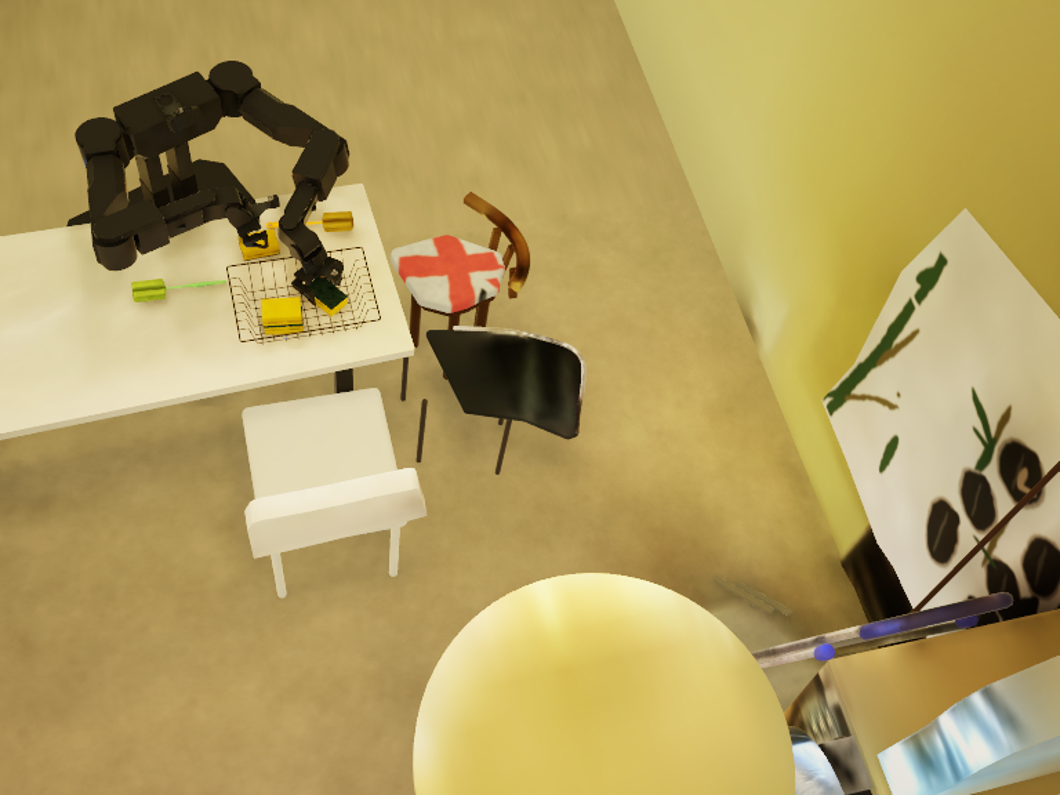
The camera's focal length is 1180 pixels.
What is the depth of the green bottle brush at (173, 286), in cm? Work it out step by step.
Real span ≈ 24.5 cm
Edges: (132, 292), (226, 280)
Span in the image = √((226 - 132)² + (292 - 280)²) = 95 px
Depth = focal length · real span / span in the image = 1180 · 24.5 / 95 = 304.3 cm
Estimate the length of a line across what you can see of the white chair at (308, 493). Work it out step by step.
Real span ≈ 42.7 cm
Edges: (248, 505), (416, 473)
Span in the image = √((416 - 248)² + (505 - 473)²) = 171 px
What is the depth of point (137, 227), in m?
2.915
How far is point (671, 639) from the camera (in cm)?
212.0
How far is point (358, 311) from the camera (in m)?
3.248
